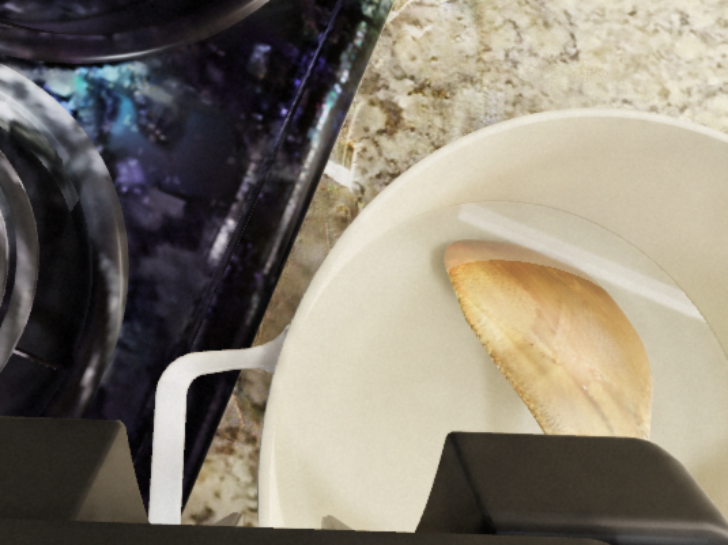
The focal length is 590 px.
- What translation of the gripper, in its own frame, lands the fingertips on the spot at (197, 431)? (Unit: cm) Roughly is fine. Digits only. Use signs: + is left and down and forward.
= 3, 2, 6
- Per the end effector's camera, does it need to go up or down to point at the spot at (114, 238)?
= up
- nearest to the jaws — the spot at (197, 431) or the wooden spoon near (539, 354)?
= spot at (197, 431)
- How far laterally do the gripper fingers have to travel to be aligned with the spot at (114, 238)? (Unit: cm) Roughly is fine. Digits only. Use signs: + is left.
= 7
